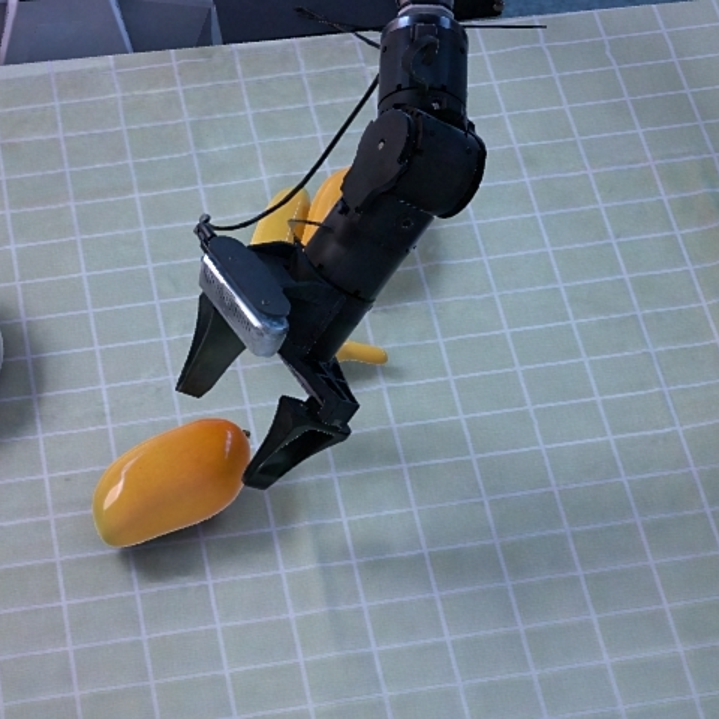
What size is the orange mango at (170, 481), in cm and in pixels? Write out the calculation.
True size ≈ 11.3 cm
Edges: (93, 510), (251, 451)
Size in the image = √((251 - 93)² + (510 - 451)²) = 169 px
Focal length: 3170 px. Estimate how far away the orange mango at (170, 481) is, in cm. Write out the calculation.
Depth = focal length × true size / size in the image = 3170 × 11.3 / 169 = 212.0 cm
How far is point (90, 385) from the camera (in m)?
2.196
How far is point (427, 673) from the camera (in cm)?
200.1
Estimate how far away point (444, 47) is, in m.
2.020
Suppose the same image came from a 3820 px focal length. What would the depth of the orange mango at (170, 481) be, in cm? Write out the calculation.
Depth = focal length × true size / size in the image = 3820 × 11.3 / 169 = 255.4 cm
